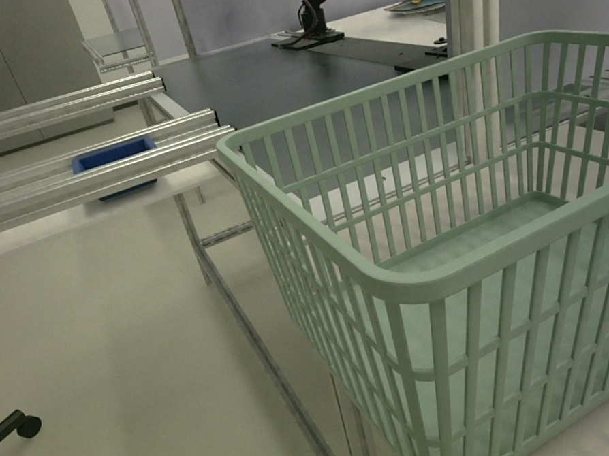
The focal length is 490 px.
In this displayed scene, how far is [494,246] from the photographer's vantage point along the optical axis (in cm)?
14.0

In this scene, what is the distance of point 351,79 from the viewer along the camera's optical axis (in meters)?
0.877

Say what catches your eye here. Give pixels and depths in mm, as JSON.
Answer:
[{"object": "pale green basket", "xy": [503, 373], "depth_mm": 177}]

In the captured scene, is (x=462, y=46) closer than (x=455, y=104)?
No

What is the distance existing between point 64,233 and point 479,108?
499 mm

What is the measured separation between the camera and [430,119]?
0.623m

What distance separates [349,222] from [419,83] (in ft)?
0.341

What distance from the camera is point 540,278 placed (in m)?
0.160

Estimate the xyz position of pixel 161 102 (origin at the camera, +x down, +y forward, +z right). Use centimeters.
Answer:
(-26.1, 102.6, -29.6)

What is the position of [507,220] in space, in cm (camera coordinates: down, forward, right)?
(-0.6, 38.8, 16.2)

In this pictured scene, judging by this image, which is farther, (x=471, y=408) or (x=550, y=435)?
(x=550, y=435)

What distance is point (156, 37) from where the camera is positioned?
206.4cm

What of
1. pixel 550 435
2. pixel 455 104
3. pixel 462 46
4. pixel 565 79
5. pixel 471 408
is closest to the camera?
pixel 471 408

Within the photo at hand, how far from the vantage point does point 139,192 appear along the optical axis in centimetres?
66.9

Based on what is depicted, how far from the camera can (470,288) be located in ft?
0.476

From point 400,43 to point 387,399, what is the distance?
3.324 feet

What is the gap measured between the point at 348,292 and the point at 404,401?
0.117 metres

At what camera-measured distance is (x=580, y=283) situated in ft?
1.015
